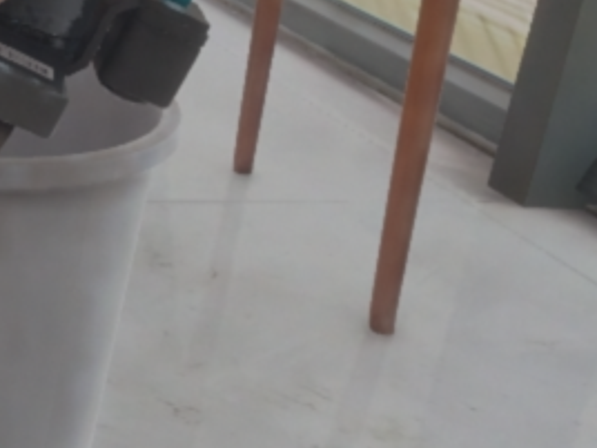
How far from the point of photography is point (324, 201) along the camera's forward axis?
4.237 ft

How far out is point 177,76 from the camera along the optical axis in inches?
18.86

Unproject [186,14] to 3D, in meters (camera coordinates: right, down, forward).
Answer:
(-0.040, -0.074, 0.472)

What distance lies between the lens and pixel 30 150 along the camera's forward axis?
0.69 meters

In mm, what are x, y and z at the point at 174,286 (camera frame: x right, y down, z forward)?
(-96, 48, 1026)

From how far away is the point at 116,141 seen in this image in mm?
653

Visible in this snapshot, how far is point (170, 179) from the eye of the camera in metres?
1.26

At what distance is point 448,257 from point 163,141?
688 mm

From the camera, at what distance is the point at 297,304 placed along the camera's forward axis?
1042mm

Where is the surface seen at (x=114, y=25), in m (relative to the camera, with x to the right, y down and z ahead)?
(-0.066, -0.071, 0.480)

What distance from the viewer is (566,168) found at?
1.42 metres

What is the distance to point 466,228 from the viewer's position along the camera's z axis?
1.30 metres

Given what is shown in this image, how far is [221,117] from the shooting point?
150.1 centimetres

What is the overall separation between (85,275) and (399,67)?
1.20 meters

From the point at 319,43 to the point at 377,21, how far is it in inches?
3.75

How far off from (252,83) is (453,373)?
0.42 m
